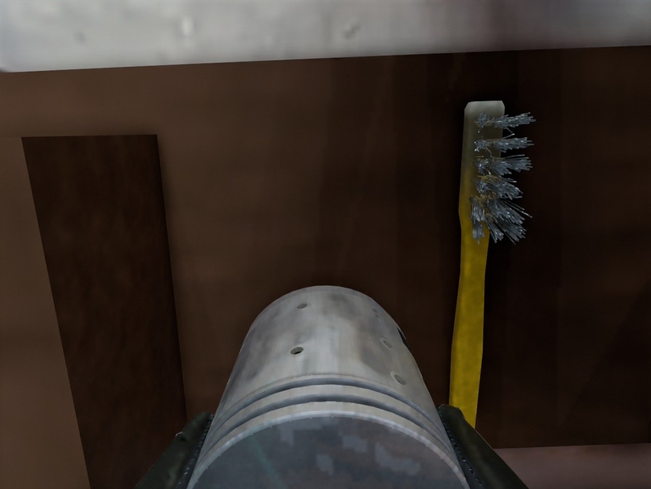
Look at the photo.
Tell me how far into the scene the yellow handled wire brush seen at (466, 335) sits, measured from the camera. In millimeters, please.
151

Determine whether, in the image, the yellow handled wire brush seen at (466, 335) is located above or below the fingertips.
above

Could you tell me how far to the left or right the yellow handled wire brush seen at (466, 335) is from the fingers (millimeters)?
right by 55

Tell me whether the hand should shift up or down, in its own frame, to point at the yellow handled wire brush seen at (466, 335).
down

